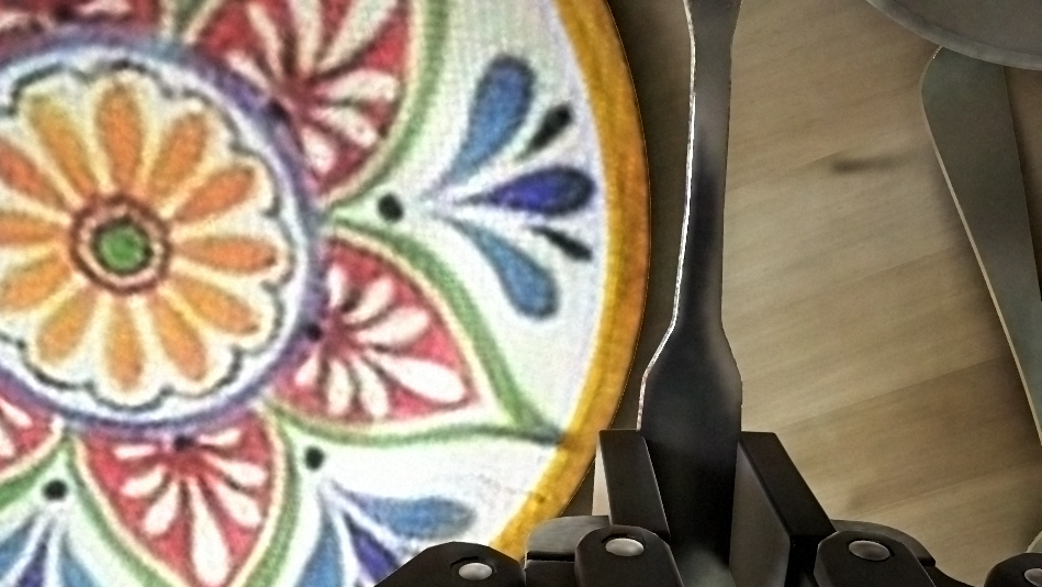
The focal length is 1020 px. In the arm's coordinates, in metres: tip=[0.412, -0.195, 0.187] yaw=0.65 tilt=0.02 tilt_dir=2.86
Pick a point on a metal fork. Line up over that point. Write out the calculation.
Metal fork: at (971, 113)
Where the gripper would land: (623, 326)
Gap right in the image ~ 0.082 m
Gap up in the image ~ 0.050 m
Image right, in the arm's axes = (cos(yaw), sin(yaw)) = (cos(0.65), sin(0.65)) = (0.796, 0.605)
Image up, in the arm's axes = (-sin(yaw), cos(yaw)) = (-0.605, 0.796)
Move = gap right * image right + gap up * image up = 0.082 * (0.796, 0.605) + 0.050 * (-0.605, 0.796) = (0.035, 0.089) m
Target = tip + move = (0.412, -0.195) + (0.035, 0.089) = (0.447, -0.106) m
Distance to move = sqrt(0.035**2 + 0.089**2) = 0.096 m
Lined up before moving (within 0.02 m)? 0.096 >= 0.02, so no
